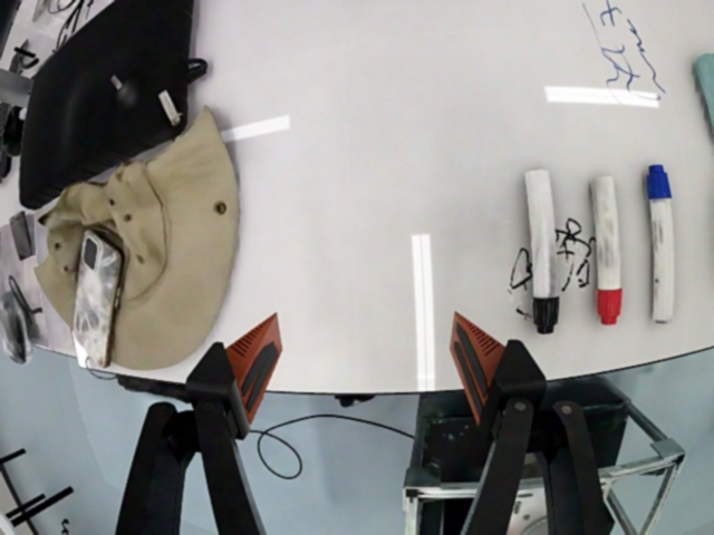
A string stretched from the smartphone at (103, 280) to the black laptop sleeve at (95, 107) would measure 0.19 m.
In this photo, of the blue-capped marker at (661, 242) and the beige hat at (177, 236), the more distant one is the beige hat.
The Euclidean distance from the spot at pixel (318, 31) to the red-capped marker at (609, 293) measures 0.32 m.
